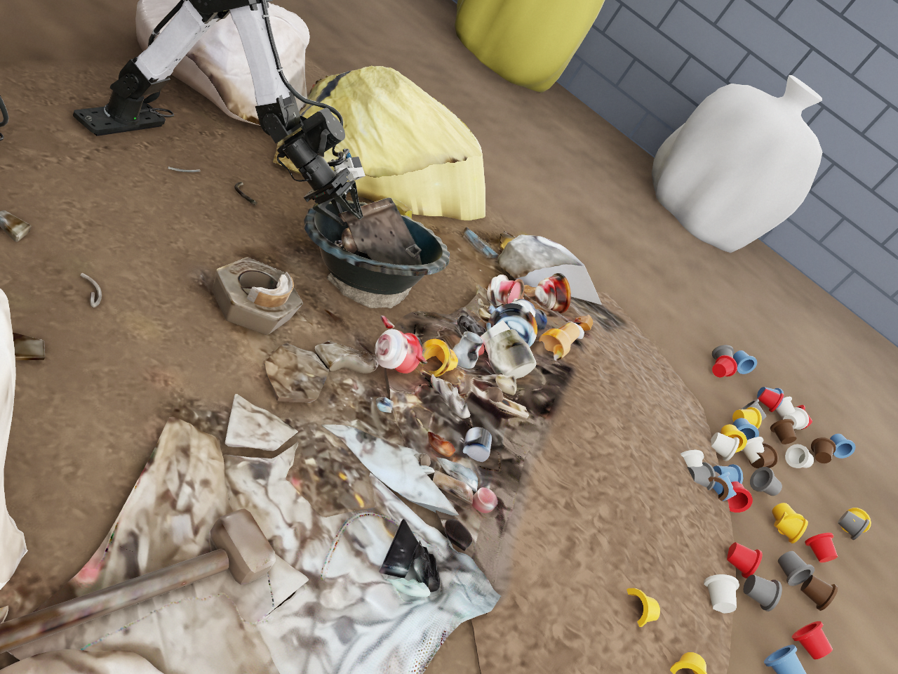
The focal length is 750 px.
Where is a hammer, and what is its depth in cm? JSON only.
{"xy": [254, 557], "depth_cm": 99.2}
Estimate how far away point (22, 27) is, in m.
1.702
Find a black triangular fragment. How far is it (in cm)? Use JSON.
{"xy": [393, 562], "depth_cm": 113.0}
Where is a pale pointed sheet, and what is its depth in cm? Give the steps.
Pixel: (374, 456)
Endpoints: (349, 426), (458, 514)
Span in the image = √((458 - 349)² + (514 - 426)²) = 140 px
Physical span ≈ 24.8 cm
Distance from the camera = focal length × physical span / span in the image = 750 × 24.8 / 140 = 132.9 cm
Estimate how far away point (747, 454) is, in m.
2.001
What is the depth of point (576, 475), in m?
1.473
